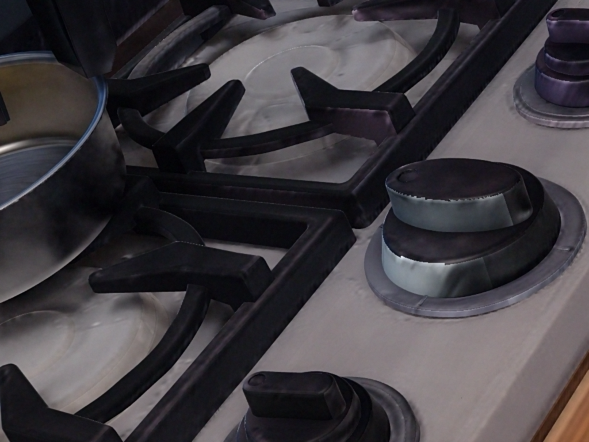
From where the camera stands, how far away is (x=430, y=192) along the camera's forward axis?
0.400 m

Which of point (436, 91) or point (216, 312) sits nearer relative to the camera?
point (216, 312)

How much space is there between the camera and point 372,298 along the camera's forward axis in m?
0.410

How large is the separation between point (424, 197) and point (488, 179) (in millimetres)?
17

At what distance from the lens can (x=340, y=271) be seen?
0.424 m

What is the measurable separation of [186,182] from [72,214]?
53mm

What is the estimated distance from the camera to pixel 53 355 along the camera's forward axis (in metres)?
0.422

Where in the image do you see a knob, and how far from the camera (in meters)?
(509, 210), 0.394 meters

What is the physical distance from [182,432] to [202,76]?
0.160 m

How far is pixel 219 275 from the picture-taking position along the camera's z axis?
0.408 m

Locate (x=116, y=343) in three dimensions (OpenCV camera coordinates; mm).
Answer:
(-47, 32, 417)

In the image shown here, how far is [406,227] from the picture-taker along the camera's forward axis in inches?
16.10

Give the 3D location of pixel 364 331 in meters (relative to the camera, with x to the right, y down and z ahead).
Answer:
(0.018, 0.028, 0.399)

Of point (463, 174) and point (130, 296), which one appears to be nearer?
point (463, 174)

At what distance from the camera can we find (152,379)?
39.0cm

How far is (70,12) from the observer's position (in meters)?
0.428

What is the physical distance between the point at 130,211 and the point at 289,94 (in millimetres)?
77

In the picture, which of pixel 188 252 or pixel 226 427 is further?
pixel 188 252
